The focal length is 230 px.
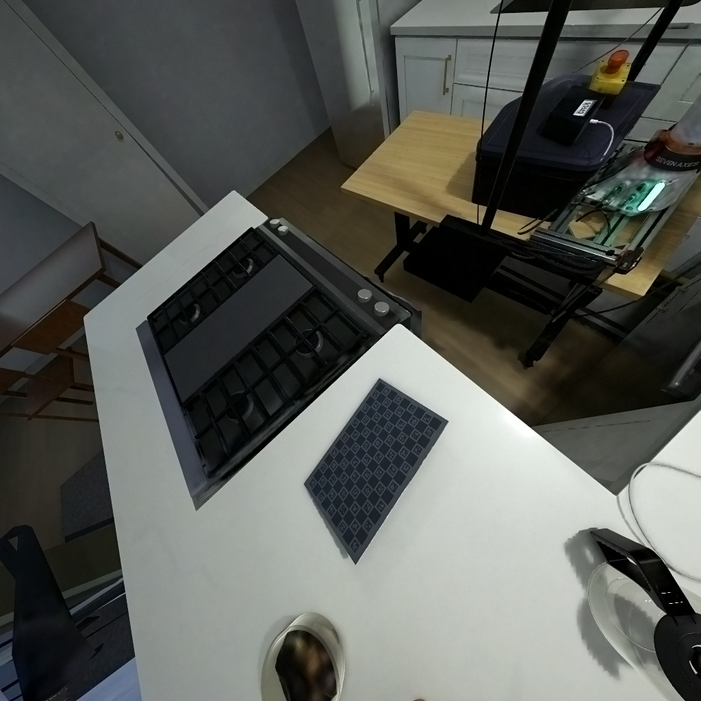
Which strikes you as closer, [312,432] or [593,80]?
[312,432]

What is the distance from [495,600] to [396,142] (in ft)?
5.48

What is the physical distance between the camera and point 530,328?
4.492 feet

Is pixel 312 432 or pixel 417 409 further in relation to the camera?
pixel 312 432

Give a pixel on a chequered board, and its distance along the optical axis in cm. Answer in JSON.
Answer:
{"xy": [357, 495], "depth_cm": 45.3}

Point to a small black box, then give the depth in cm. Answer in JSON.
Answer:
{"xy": [582, 103], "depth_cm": 62.0}

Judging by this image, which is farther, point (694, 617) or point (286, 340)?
point (286, 340)

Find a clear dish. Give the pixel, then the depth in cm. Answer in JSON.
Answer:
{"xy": [318, 625], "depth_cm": 40.2}

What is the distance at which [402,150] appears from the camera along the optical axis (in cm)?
112.8

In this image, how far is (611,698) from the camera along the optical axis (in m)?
0.31

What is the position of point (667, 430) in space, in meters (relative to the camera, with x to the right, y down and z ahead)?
(0.574, 0.146, 0.412)

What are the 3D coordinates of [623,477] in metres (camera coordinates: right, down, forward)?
(0.484, 0.225, 0.404)

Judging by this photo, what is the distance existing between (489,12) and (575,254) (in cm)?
135.5

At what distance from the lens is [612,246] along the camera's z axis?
68.3 centimetres

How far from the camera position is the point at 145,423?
0.73 metres

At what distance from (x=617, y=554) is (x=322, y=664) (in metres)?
0.50

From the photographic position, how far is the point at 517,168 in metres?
0.71

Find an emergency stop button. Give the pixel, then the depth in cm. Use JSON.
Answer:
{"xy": [613, 77], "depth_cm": 62.6}

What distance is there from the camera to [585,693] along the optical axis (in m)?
0.32

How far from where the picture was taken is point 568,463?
41.5cm

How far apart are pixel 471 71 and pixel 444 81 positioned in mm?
153
